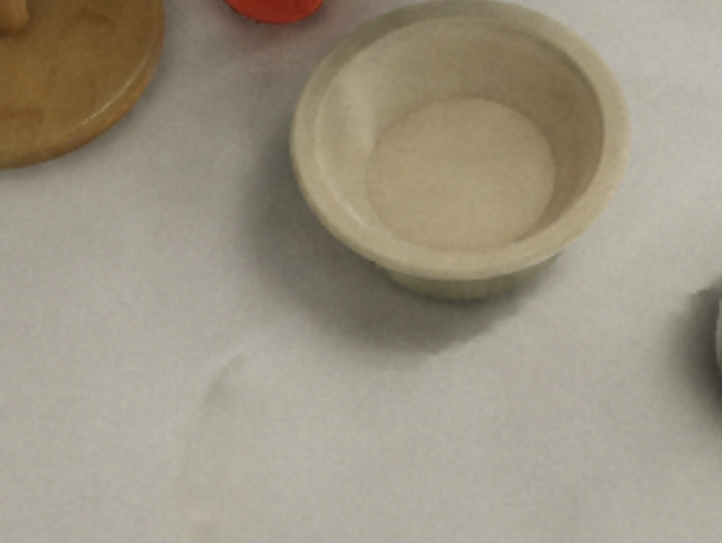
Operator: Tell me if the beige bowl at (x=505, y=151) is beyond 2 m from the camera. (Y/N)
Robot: N.
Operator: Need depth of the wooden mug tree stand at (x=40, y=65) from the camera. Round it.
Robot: Approximately 1.4 m.
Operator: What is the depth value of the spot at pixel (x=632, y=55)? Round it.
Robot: Approximately 1.4 m.
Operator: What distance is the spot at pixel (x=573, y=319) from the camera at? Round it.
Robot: Approximately 1.3 m.
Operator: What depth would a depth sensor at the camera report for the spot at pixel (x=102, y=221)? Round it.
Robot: Approximately 1.4 m.
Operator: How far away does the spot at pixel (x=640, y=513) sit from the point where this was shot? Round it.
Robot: Approximately 1.3 m.
